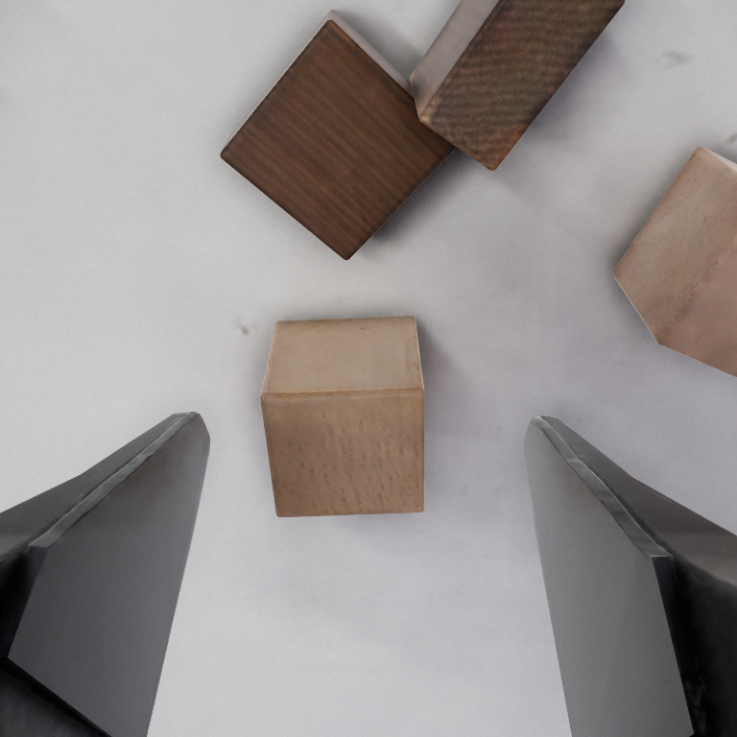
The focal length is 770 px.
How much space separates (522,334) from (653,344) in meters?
0.029

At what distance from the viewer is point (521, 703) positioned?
0.238 meters

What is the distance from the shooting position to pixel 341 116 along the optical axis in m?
0.130

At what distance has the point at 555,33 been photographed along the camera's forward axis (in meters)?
0.110

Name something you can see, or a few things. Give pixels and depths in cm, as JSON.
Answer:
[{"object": "light wooden cube", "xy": [333, 398], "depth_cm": 14.2}]

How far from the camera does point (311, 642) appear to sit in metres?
0.223

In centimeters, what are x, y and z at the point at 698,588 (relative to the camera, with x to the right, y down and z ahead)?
(3.4, 2.3, 7.9)

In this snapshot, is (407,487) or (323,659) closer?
(407,487)

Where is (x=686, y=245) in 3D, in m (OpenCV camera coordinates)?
(0.057, -0.022, 0.138)

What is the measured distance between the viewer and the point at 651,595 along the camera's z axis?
8.7 centimetres

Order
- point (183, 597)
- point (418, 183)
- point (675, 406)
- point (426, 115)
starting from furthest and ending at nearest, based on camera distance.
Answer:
1. point (183, 597)
2. point (675, 406)
3. point (418, 183)
4. point (426, 115)

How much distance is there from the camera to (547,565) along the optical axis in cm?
13.8

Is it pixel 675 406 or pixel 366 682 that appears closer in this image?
pixel 675 406

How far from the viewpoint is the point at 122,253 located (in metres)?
0.159

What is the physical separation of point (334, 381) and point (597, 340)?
0.208ft

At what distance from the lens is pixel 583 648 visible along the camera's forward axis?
116 mm

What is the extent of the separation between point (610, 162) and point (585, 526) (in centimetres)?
7.5

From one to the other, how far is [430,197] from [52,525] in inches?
3.70
